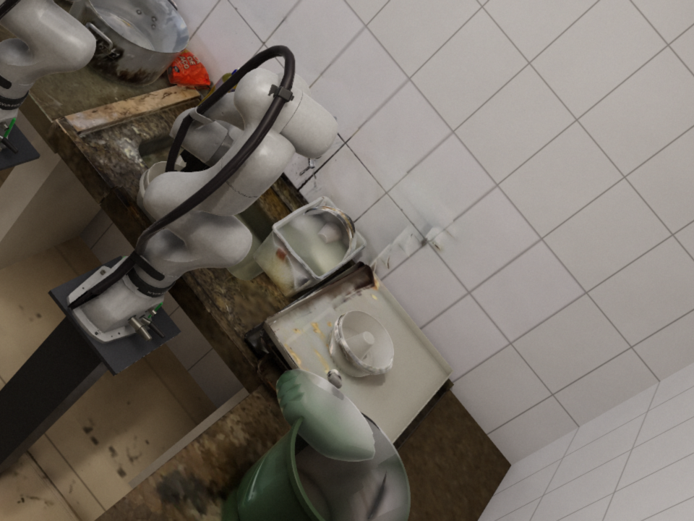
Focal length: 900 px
### What is the depth value of the translucent plastic tub seen at (301,249)?
2.56m

### Which is nearest the camera out of the point at (682,490) and the ring mould seen at (366,344)?
The point at (682,490)

### In this picture, how far from the camera is the point at (50,171)?
2.58m

### What is the direct line distance between the point at (50,171) and the ring mould seen at (366,344)?
1.03m

### how far away is the point at (562,239) from the camera in this shot
2.45m

### Depth of the point at (678,96) from the viewer?
2.19m

### Identify whichever of the point at (339,293) and the point at (623,5) lies farther from the camera.
The point at (339,293)

